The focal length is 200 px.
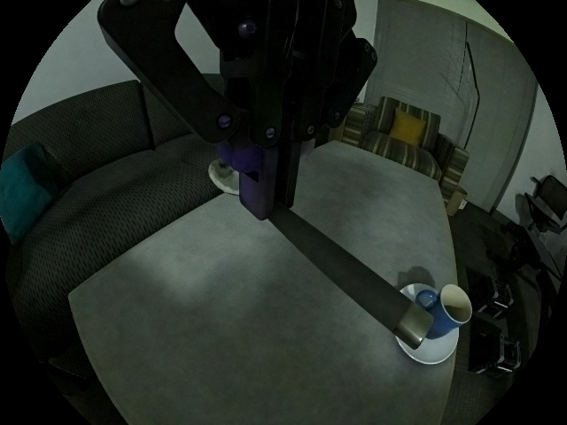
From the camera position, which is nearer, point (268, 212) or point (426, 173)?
point (268, 212)

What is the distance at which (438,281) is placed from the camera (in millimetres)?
281

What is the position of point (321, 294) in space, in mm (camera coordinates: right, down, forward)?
(54, 117, 262)

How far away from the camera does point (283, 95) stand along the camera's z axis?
0.281ft

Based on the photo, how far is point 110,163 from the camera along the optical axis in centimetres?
55.5

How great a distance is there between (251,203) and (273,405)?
8.38 inches

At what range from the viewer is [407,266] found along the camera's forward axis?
31.2 cm

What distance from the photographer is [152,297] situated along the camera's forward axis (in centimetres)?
22.0

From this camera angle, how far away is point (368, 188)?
544 millimetres

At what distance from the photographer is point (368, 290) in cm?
6.3

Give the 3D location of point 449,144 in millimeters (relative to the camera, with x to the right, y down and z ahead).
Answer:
(1107, -452, 932)

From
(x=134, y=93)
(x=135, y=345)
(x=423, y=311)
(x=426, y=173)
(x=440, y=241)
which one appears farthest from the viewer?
(x=426, y=173)

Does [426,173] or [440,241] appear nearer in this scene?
[440,241]

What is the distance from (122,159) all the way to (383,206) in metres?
0.93

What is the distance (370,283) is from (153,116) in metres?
0.99

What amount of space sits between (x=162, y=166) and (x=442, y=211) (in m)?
0.93

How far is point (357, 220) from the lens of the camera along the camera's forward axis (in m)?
0.41
